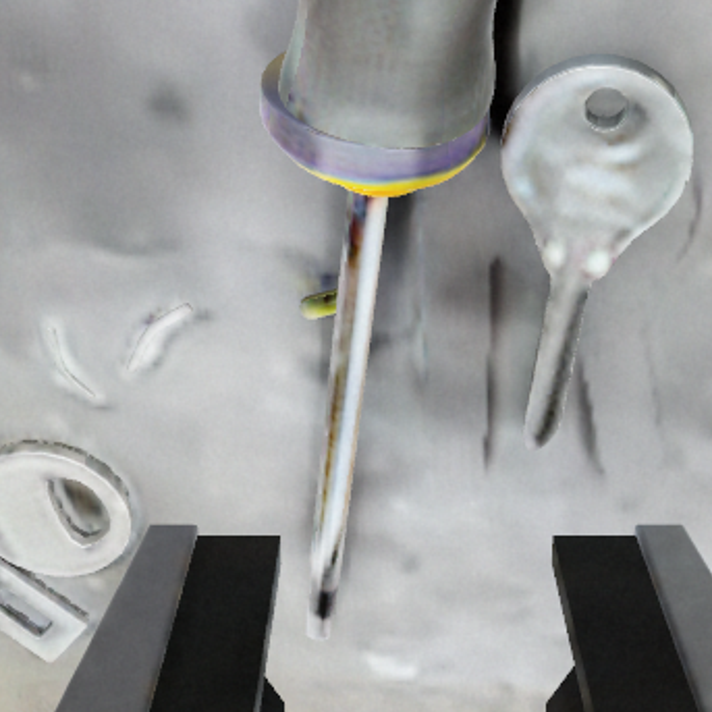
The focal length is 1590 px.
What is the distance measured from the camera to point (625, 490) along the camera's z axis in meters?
0.21

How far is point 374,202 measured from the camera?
0.17 meters

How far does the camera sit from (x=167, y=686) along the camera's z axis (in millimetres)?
117

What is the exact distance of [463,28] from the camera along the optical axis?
156mm

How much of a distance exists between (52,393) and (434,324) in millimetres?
54

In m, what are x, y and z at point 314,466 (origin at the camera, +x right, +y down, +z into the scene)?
(-0.006, 0.015, 0.217)

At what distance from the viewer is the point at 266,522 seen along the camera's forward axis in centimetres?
22.4

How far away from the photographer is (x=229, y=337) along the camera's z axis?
0.678 ft

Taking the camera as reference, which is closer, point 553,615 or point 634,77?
point 634,77

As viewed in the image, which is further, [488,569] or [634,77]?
[488,569]

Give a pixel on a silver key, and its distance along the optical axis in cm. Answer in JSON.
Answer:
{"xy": [584, 223], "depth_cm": 18.6}

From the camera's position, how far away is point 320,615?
226mm

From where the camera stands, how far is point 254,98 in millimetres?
186

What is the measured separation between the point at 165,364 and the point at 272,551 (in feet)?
0.25

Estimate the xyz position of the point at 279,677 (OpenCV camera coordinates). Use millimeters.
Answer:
(-12, 49, 242)

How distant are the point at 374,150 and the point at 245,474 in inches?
2.82

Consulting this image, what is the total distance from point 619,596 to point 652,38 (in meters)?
0.07
